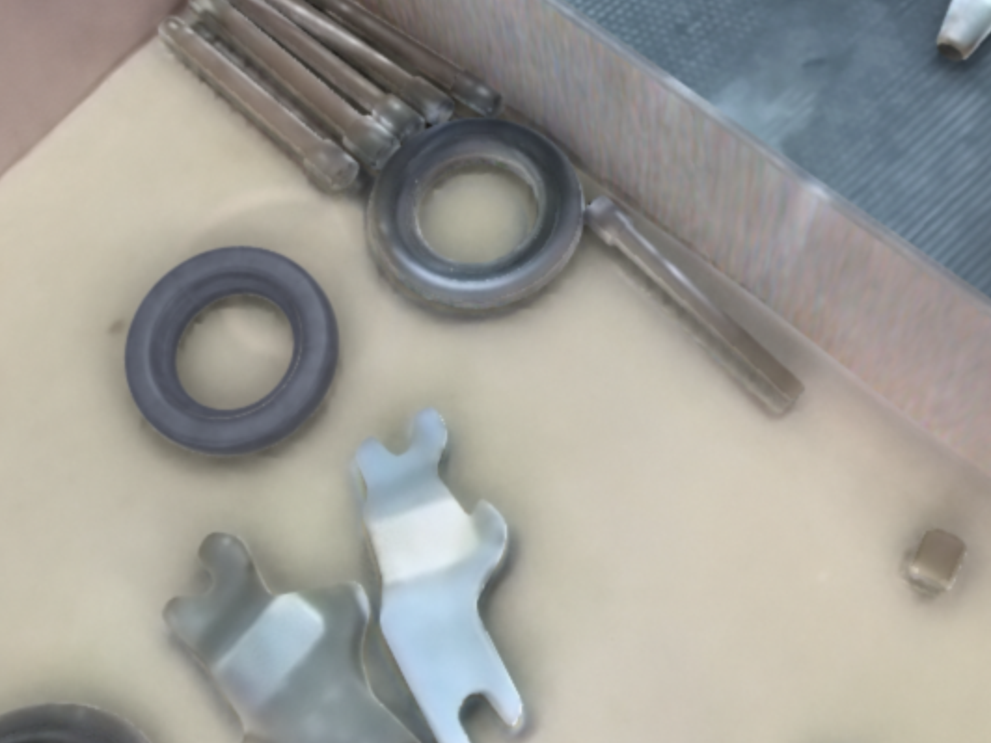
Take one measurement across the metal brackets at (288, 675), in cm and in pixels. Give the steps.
True span ≈ 2.8 cm
Edge pixels: (234, 710), (366, 627)
Span in pixels = √((366 - 234)² + (710 - 627)²) = 156 px
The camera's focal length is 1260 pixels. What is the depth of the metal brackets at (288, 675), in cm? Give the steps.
Depth = focal length × true span / span in pixels = 1260 × 2.8 / 156 = 22.6 cm
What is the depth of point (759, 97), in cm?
28.0
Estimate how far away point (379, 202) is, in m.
0.267
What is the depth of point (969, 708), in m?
0.228
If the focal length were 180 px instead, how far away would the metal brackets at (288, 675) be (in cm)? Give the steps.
Depth = focal length × true span / span in pixels = 180 × 2.8 / 156 = 3.2 cm
